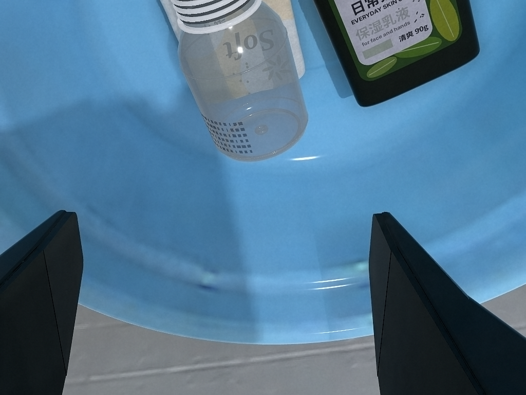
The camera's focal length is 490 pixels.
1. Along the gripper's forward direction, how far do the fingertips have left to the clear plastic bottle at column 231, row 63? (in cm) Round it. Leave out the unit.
9
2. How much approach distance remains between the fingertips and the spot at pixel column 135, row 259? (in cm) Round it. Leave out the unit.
10
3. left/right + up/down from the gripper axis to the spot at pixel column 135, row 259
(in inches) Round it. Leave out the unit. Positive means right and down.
[-2, 2]
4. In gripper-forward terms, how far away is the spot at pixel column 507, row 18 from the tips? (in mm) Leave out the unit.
154
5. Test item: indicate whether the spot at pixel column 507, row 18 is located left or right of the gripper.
right
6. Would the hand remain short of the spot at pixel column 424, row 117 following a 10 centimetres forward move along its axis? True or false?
True
